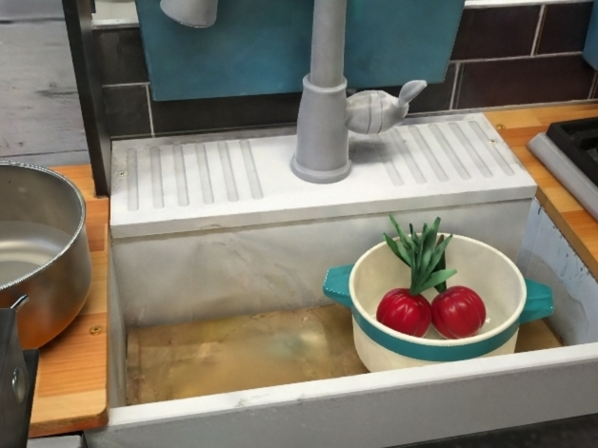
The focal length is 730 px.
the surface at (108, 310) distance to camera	45.4 cm.
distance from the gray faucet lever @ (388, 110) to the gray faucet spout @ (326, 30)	8.1 cm.
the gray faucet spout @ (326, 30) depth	50.0 cm.
